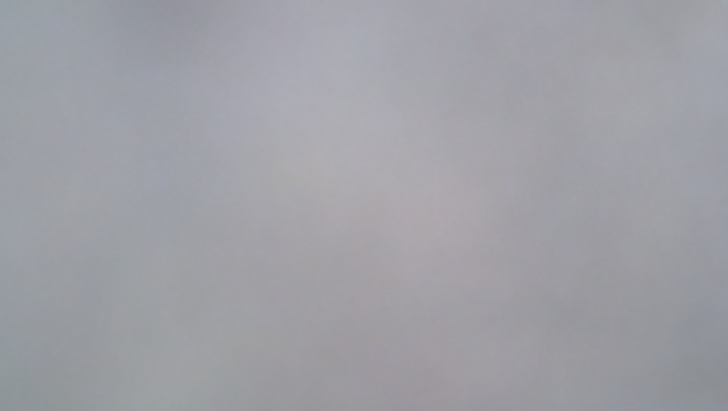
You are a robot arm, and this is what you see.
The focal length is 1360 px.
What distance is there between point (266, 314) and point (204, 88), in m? 0.027
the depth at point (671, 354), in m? 0.168
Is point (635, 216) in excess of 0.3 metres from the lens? Nope.
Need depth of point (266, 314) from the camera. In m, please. 0.157
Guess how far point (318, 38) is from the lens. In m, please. 0.157
